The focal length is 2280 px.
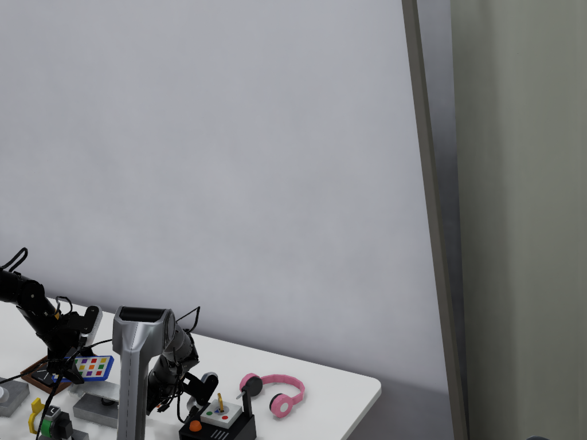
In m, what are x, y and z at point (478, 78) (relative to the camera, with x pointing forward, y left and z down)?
(4.189, -0.341, -0.260)

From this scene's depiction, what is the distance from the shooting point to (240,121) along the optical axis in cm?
436.0

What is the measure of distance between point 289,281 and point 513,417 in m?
0.528

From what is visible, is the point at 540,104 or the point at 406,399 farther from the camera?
the point at 406,399

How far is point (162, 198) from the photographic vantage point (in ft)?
14.988

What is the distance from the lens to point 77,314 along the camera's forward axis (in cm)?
442.3

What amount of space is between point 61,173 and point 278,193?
51.8 cm

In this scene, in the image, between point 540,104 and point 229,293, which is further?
point 229,293

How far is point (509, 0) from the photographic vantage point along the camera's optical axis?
403.6 centimetres

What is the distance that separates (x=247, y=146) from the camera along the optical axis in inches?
172.67

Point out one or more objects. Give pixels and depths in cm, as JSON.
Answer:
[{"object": "headphones", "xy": [277, 407], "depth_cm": 439.1}, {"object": "yellow plate", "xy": [38, 404], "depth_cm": 434.4}]

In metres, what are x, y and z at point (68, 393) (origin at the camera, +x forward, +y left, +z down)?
(4.533, 0.448, 0.346)

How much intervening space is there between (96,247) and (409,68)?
37.26 inches

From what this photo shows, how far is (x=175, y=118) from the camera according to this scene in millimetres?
4438

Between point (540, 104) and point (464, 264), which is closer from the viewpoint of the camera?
point (540, 104)

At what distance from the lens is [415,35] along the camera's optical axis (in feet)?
13.294

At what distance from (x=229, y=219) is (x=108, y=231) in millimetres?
314

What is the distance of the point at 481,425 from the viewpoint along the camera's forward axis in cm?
465.9
